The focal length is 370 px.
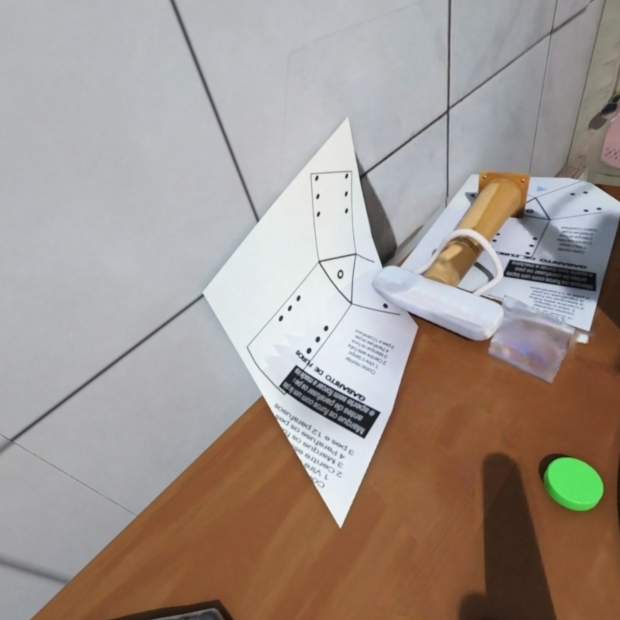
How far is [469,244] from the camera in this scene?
1.374ft

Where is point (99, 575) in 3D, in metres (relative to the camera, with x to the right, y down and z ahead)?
(-0.172, 0.217, 0.298)

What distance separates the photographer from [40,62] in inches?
8.14

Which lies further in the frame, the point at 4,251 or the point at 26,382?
the point at 26,382

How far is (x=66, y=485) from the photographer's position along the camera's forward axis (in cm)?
30.0

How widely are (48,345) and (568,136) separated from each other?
1.094m

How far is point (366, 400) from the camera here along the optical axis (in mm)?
341

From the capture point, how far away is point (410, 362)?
1.223ft

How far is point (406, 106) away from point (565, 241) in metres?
0.242

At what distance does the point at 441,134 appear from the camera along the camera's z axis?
50.7 centimetres

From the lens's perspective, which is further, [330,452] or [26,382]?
[330,452]

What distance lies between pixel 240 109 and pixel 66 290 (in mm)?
185

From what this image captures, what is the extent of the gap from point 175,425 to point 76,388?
0.105 metres

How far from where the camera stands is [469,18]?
1.512ft

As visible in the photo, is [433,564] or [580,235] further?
[580,235]

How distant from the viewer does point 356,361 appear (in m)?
0.369

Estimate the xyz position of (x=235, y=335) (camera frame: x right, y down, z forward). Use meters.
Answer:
(-0.069, 0.024, 0.347)
